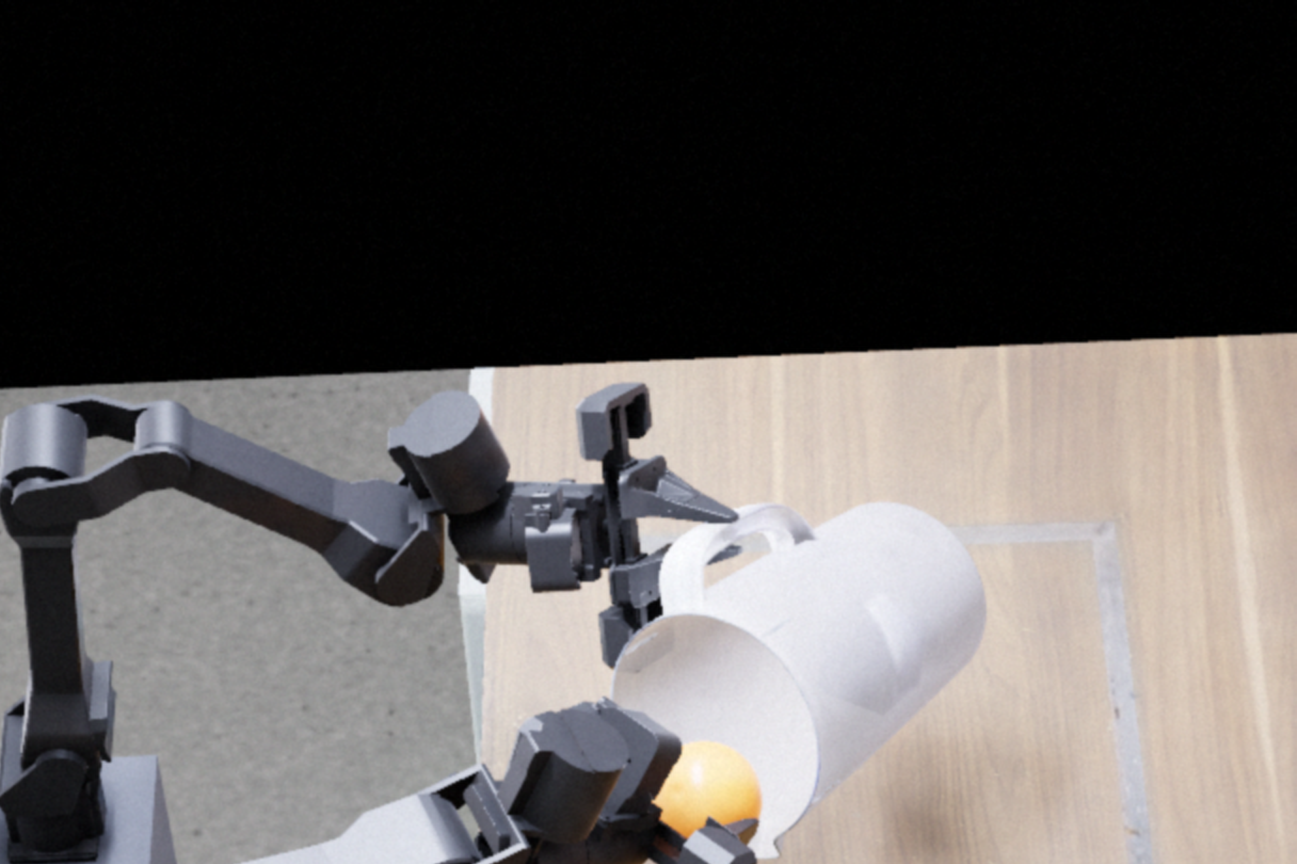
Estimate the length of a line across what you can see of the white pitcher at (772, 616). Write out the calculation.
True span ≈ 20.1 cm
Edges: (685, 532), (894, 733)
Span in the image = √((894 - 685)² + (733 - 532)²) = 290 px
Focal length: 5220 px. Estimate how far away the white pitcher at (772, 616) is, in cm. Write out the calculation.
Depth = focal length · true span / span in the image = 5220 · 20.1 / 290 = 361.8 cm
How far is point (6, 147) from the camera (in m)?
1.85
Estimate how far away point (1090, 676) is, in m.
3.79
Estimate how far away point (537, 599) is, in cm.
387.6
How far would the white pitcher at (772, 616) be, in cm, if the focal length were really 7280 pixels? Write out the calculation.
Depth = focal length · true span / span in the image = 7280 · 20.1 / 290 = 504.6 cm
